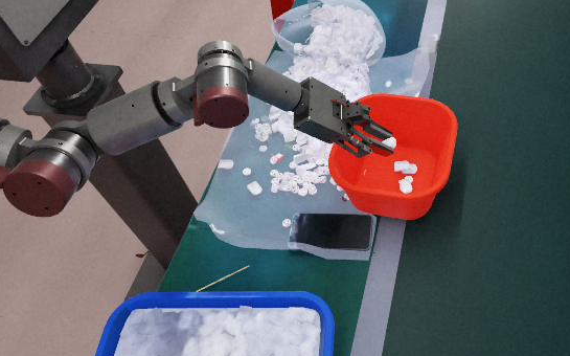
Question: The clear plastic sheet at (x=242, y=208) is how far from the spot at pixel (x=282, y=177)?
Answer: Around 11.1 centimetres

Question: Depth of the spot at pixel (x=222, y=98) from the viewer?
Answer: Around 67.3 centimetres

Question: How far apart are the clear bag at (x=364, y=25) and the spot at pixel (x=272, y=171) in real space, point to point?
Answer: Around 43.3 centimetres

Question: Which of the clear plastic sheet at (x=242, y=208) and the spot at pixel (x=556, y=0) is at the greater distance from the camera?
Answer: The spot at pixel (x=556, y=0)

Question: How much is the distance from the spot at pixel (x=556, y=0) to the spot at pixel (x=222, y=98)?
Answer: Around 114.1 centimetres

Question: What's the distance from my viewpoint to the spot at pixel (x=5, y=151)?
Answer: Around 72.1 centimetres

